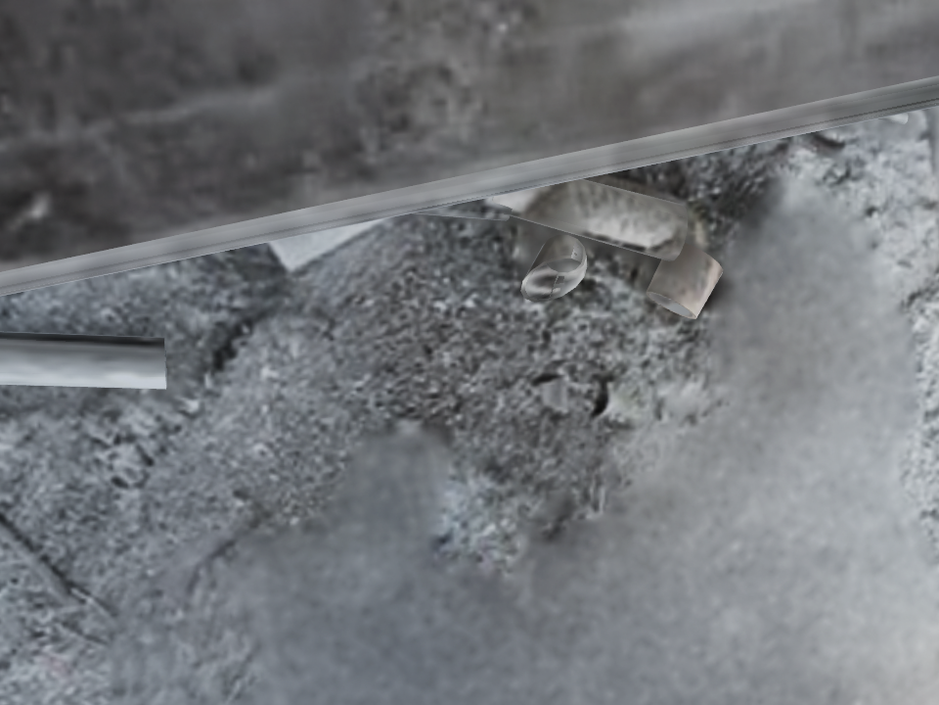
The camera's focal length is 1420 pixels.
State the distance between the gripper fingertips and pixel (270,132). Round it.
Estimated at 5 inches.
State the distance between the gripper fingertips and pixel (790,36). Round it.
Estimated at 6 inches.
